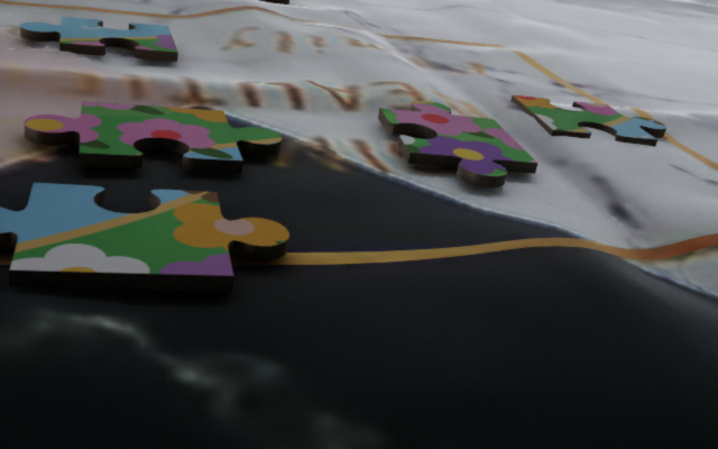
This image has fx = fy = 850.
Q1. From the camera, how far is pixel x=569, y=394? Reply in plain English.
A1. I'd estimate 0.11m.

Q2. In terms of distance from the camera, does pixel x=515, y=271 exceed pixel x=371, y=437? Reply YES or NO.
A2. YES.

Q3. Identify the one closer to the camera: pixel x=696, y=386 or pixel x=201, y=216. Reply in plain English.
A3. The nearer one is pixel x=696, y=386.

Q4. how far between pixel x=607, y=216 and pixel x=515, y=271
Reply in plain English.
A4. Approximately 0.05m.

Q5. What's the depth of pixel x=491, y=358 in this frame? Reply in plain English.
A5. 0.12m, roughly.

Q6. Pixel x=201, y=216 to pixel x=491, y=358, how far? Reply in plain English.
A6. approx 0.05m

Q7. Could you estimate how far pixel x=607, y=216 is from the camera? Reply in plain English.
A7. About 0.18m from the camera.

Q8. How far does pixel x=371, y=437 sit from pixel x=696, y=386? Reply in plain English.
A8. 0.05m

